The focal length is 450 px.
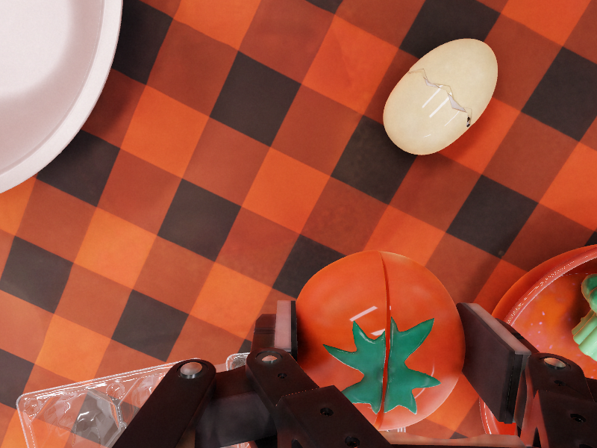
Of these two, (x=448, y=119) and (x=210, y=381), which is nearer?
(x=210, y=381)

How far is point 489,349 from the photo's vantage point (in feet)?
0.444

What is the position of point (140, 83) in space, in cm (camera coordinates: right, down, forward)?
(-9.3, -8.3, 25.7)

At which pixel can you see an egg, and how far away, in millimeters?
[476,74], 223 millimeters

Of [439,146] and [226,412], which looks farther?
[439,146]

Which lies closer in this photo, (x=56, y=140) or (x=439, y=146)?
(x=56, y=140)

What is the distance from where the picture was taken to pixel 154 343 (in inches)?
11.57

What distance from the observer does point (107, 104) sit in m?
0.259

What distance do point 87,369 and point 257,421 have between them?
235 mm

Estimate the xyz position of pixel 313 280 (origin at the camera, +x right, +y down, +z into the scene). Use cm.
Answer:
(0.5, 1.9, 15.1)

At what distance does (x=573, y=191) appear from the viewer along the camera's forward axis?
284 millimetres

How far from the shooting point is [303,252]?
28.5cm

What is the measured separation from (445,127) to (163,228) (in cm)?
17.3

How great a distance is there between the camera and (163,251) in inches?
11.03

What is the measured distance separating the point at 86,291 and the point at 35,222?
54 millimetres

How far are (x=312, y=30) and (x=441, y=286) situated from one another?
174mm

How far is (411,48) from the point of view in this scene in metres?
0.261

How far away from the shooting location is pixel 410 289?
0.138 m
